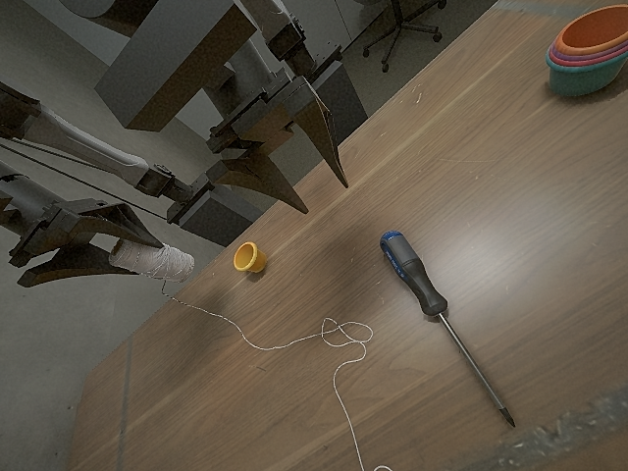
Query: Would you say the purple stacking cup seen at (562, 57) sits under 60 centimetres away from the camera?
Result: Yes
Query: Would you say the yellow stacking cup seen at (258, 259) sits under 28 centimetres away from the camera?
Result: No
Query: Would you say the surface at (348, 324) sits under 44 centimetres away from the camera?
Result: Yes
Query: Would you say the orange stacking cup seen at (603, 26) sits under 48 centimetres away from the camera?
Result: Yes
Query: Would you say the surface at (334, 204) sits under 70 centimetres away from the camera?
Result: Yes
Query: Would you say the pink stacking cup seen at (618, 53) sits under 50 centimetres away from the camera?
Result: Yes
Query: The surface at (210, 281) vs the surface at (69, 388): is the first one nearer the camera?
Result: Yes
